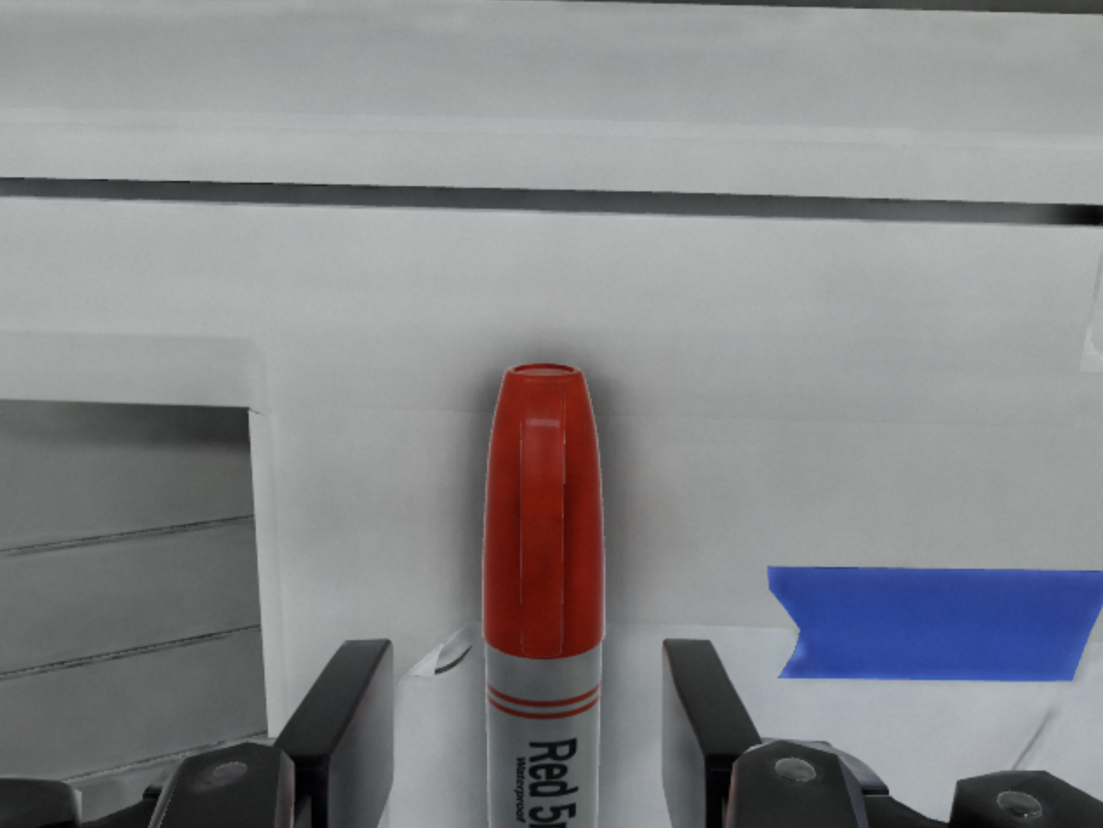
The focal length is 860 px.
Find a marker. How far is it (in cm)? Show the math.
Position in the image: (543, 719)
Opposite edges: (489, 823), (596, 823)
Apparent span = 596 - 489 = 107 px
True span ≈ 2.1 cm
Depth = focal length × true span / apparent span = 860 × 2.1 / 107 = 16.9 cm
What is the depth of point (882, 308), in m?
0.154
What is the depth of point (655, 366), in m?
0.157
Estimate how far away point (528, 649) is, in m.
0.148
